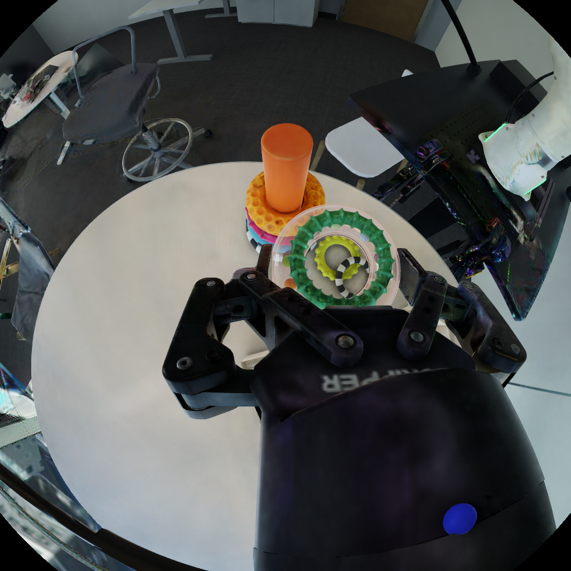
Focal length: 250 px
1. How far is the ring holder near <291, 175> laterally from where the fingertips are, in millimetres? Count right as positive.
-29
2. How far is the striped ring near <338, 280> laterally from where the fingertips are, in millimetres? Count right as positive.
36
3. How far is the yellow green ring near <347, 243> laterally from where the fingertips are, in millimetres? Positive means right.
52
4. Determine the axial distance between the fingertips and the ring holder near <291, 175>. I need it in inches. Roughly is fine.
2
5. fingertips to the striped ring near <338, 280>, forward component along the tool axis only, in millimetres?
124
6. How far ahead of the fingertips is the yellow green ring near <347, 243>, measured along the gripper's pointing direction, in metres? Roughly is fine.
0.17
